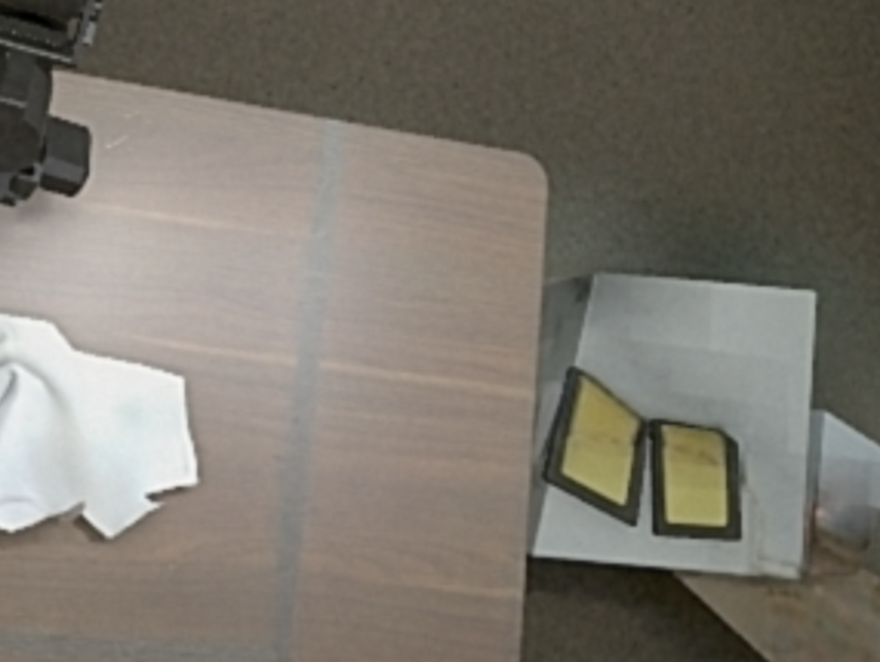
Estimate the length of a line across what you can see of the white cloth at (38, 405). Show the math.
Physical size ≈ 16.5 cm
Edge pixels: (23, 317), (59, 520)
Apparent size = √((59 - 23)² + (520 - 317)²) = 206 px
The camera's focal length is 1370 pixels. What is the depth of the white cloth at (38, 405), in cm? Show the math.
Distance from the camera = focal length · physical size / apparent size = 1370 · 16.5 / 206 = 109.7 cm
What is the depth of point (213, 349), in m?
1.163
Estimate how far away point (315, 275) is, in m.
1.201
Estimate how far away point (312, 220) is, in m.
1.210
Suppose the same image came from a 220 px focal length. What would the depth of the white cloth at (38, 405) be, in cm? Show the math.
Distance from the camera = focal length · physical size / apparent size = 220 · 16.5 / 206 = 17.6 cm
